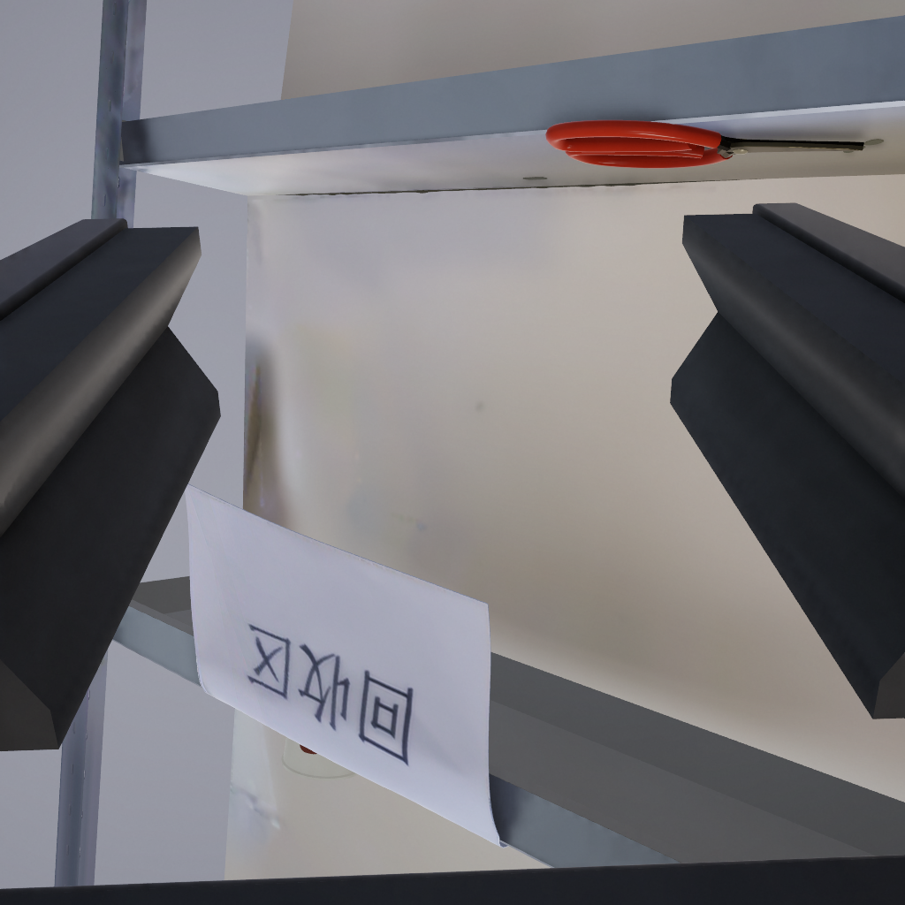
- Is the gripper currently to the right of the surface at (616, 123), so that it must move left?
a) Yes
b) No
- b
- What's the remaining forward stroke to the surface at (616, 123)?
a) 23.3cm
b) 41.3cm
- b
